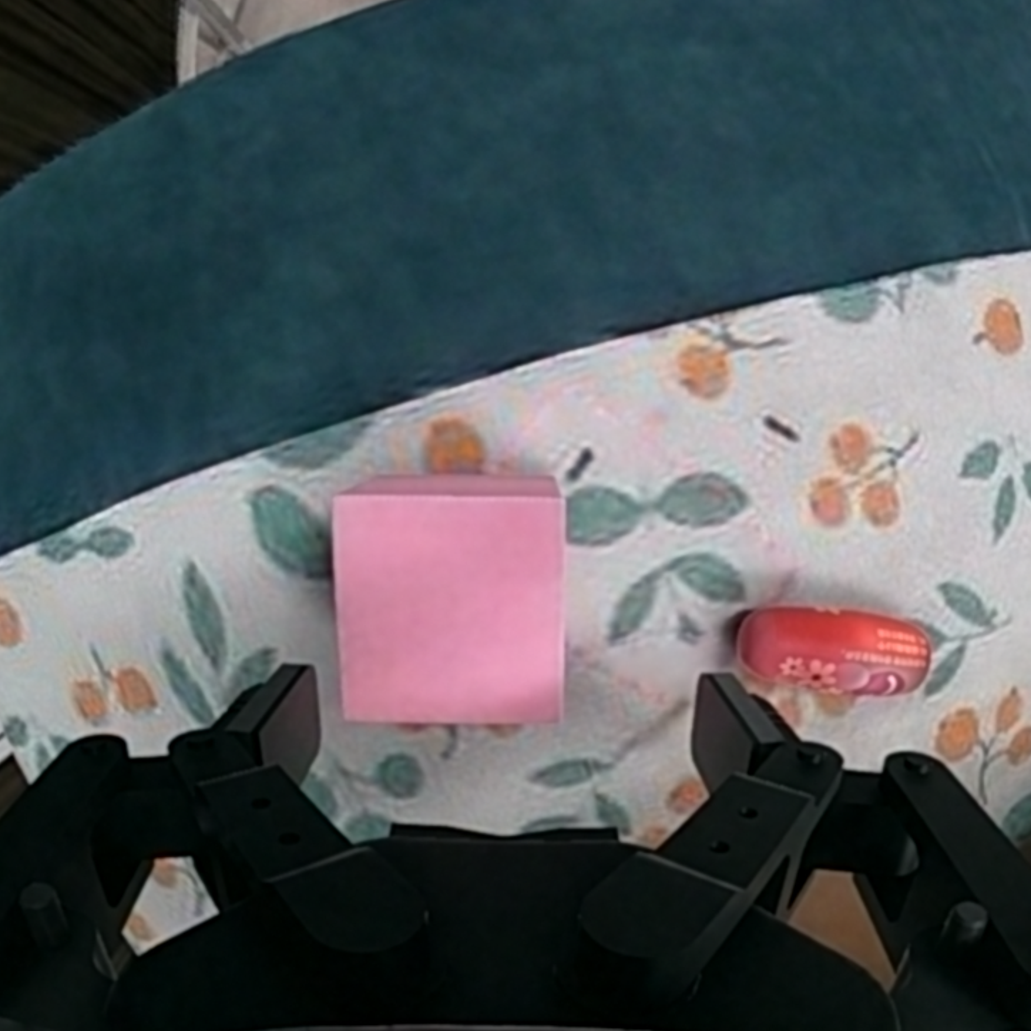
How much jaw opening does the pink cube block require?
Roughly 2.6 inches
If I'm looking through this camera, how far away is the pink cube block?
Roughly 7.7 inches
